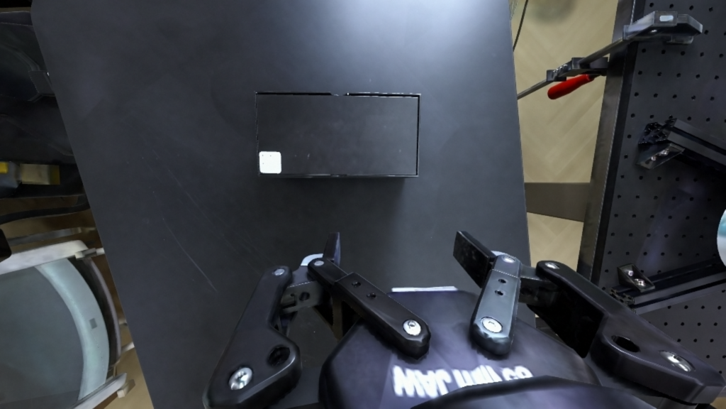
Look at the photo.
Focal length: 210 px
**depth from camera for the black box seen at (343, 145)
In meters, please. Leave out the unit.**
0.258

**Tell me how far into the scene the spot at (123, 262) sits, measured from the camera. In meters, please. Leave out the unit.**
0.340

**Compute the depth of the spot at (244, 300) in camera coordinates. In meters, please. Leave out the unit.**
0.353

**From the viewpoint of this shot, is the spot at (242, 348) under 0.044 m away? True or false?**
false

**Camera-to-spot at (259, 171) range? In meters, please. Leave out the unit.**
0.258

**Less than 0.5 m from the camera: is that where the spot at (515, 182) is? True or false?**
true

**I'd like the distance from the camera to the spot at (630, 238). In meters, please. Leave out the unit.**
0.334

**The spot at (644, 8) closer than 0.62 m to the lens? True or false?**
true

